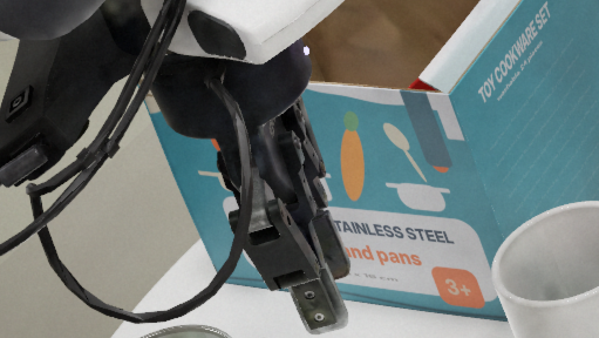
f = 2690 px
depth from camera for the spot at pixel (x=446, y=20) approx. 1.61 metres
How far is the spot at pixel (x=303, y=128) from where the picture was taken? approx. 1.30 metres
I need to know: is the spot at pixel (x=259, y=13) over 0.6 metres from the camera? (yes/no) yes
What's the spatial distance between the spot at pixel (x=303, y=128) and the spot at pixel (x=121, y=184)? approx. 1.86 metres
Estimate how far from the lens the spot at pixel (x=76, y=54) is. approx. 1.25 metres
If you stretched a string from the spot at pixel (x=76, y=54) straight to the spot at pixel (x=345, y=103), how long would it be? approx. 0.25 metres
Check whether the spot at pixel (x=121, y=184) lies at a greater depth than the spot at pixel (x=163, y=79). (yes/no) yes
